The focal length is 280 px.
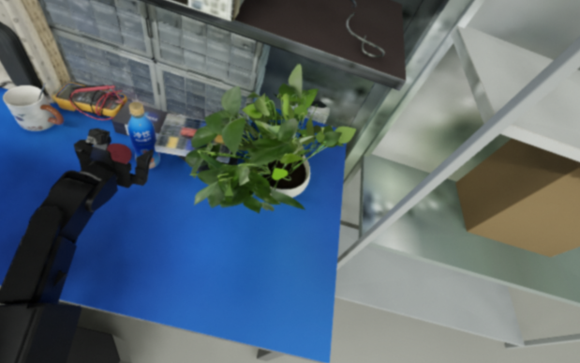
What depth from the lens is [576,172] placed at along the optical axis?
2.344ft

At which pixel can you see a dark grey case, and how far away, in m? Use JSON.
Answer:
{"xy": [7, 38], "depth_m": 0.675}

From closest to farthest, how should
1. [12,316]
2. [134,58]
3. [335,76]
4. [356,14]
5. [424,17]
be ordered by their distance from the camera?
1. [12,316]
2. [356,14]
3. [424,17]
4. [134,58]
5. [335,76]

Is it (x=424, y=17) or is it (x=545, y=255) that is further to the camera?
(x=545, y=255)

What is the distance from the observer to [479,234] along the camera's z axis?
1.020 metres

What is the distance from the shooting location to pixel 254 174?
2.105 ft

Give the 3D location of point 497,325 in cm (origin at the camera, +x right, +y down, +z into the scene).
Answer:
(110.2, 75.8, 150.7)

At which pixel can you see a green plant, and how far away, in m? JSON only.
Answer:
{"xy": [278, 177], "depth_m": 0.635}

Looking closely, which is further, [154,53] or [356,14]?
[154,53]

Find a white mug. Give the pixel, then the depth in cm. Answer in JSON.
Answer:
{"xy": [30, 113], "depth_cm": 73.9}

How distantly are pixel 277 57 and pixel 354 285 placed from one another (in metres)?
1.126

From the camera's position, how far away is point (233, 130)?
63.2 cm

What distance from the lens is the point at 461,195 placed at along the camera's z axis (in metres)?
1.101

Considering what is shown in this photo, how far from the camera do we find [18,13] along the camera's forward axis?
25.68 inches

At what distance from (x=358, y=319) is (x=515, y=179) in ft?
3.279

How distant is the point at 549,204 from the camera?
82.8cm

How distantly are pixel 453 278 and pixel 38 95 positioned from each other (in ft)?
6.439

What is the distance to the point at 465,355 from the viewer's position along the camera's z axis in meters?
1.510

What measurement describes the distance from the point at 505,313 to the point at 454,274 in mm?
318

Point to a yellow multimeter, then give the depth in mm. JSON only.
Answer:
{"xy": [110, 105], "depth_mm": 849}

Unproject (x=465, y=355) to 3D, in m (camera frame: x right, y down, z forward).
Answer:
(0.925, 0.909, 1.508)
